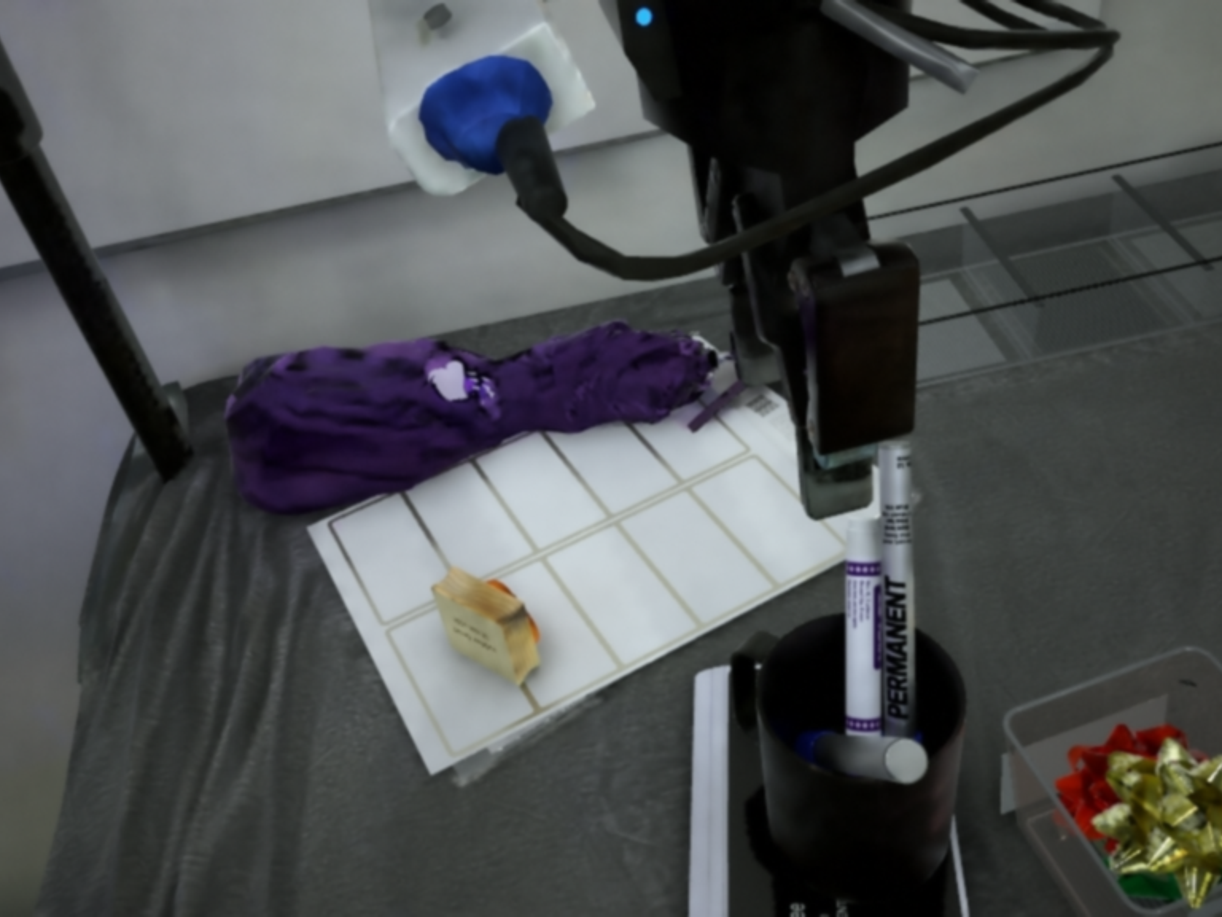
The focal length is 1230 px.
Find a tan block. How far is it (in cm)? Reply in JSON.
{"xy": [498, 626], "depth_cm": 63.2}
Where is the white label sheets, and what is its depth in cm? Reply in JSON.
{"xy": [651, 508], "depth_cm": 75.2}
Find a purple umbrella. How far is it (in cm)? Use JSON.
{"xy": [384, 441], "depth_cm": 75.8}
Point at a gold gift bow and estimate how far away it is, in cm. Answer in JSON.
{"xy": [1198, 811], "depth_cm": 46.2}
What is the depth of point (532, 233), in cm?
88.4
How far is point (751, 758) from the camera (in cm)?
59.7
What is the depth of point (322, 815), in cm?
62.6
